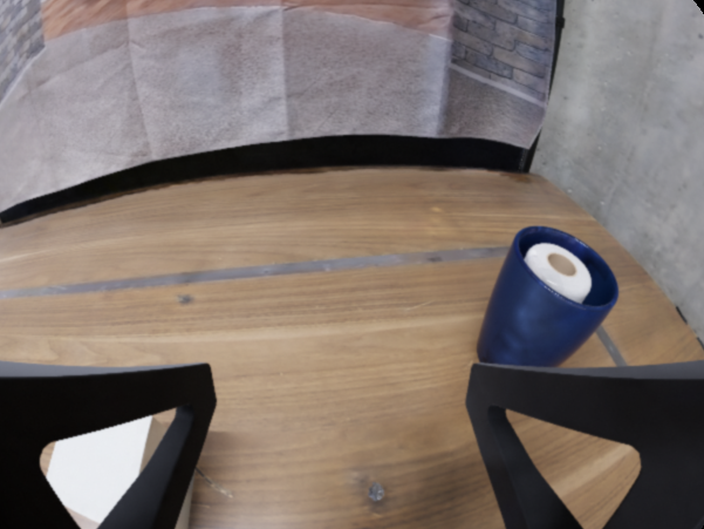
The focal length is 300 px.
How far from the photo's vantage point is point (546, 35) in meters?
0.32

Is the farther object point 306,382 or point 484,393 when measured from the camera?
point 306,382

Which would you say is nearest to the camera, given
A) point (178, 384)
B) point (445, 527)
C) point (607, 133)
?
point (178, 384)

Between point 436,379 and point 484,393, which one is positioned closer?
point 484,393

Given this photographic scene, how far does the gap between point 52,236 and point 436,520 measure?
2.120 ft

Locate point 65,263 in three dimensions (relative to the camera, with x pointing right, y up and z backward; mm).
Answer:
(-405, 4, -295)

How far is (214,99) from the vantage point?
35.9cm

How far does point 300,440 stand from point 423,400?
9.1cm

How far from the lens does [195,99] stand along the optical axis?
35.1 cm

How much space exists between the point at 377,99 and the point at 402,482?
17.67 inches

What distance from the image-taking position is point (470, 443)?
17.4 centimetres

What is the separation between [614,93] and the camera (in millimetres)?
338

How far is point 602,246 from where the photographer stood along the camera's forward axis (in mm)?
372

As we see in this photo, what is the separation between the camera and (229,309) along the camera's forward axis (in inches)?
10.22

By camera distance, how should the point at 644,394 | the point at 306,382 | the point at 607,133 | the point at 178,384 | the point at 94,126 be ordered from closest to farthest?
1. the point at 644,394
2. the point at 178,384
3. the point at 306,382
4. the point at 94,126
5. the point at 607,133

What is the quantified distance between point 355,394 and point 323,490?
0.07 metres

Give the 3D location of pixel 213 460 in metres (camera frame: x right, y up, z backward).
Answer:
(-0.090, -0.129, -0.157)

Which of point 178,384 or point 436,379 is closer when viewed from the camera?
point 178,384

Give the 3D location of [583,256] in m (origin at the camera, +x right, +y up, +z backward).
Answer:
(0.172, 0.007, -0.181)

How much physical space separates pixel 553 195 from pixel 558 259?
1.410ft

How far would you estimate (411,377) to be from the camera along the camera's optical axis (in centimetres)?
21.7

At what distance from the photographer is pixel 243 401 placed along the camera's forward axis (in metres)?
0.19

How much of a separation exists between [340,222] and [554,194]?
444 millimetres
